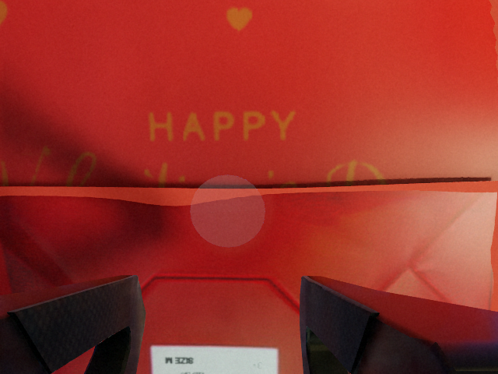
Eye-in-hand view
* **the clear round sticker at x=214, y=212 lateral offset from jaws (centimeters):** 0.4 to the left
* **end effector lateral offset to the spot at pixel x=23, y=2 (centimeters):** 6.4 to the left
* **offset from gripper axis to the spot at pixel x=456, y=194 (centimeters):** 7.2 to the right, 1.3 up
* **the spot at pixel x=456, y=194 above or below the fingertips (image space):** above
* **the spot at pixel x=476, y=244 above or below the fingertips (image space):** above
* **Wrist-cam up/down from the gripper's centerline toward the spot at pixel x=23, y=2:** up
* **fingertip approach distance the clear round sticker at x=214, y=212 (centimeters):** 4.4
